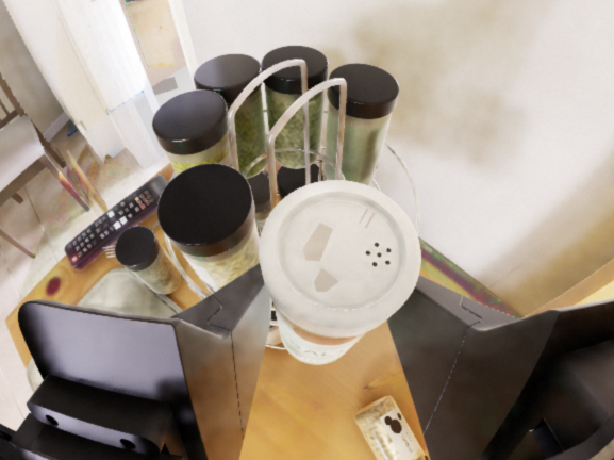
Estimate how much forward motion is left before the fingertips come level with the spice jar at (403, 454). Don't use digits. two inches
Which way should the end effector shift to line up with the spice jar at (403, 454), left or right? right
How far should the fingers shift up or down, in the wrist frame, to be in line with the spice jar at (403, 454)? Don't use digits. down nine inches
